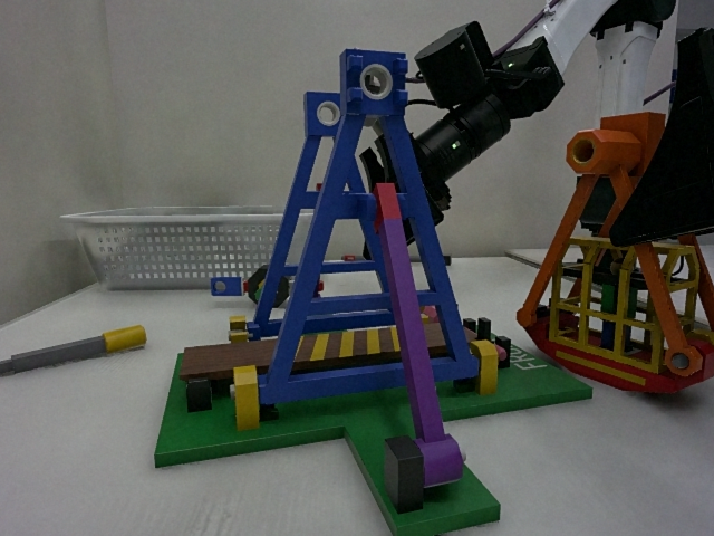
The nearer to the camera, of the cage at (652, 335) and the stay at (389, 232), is the stay.
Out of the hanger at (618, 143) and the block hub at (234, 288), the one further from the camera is the block hub.
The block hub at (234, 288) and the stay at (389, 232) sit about 38 cm from each other.
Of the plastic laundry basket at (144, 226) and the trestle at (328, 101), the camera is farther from the plastic laundry basket.
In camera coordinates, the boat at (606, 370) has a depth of 35 cm.
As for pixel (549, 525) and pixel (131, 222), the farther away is pixel (131, 222).
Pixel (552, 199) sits 99 cm from the camera.
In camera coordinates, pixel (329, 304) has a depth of 28 cm.
